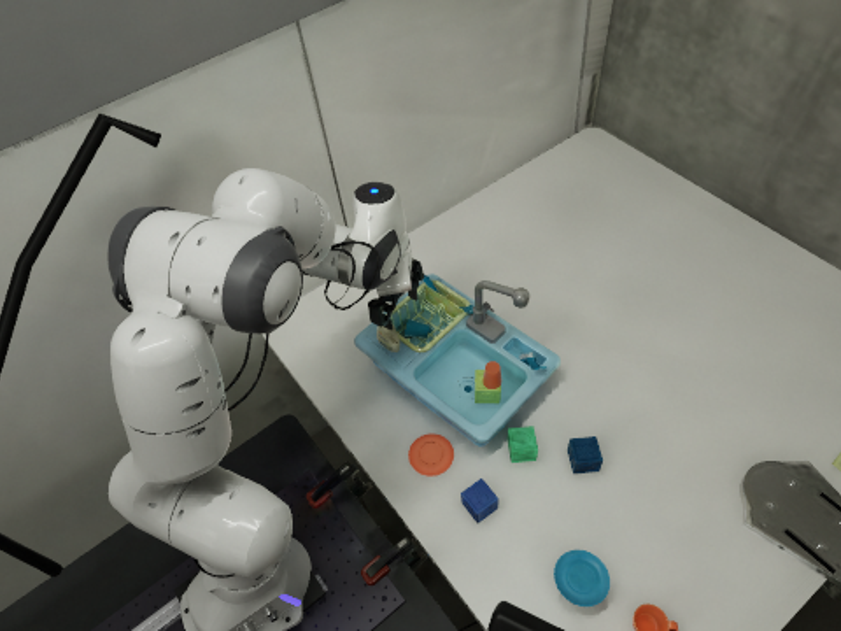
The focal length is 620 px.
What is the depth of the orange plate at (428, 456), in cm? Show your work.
Actual size ≈ 9.4 cm
Opposite edges: (415, 471), (446, 440)
Size in pixels = √((446 - 415)² + (471 - 440)²) = 44 px
Distance = focal length · actual size / size in pixels = 620 · 9.4 / 44 = 132.5 cm
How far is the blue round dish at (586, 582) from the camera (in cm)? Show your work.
Actual size ≈ 9.4 cm
Opposite edges: (581, 550), (581, 606)
Size in pixels = 606 - 550 = 56 px
Distance = focal length · actual size / size in pixels = 620 · 9.4 / 56 = 104.1 cm
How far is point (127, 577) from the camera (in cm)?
112.5
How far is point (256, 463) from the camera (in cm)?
123.6
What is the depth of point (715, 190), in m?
1.712
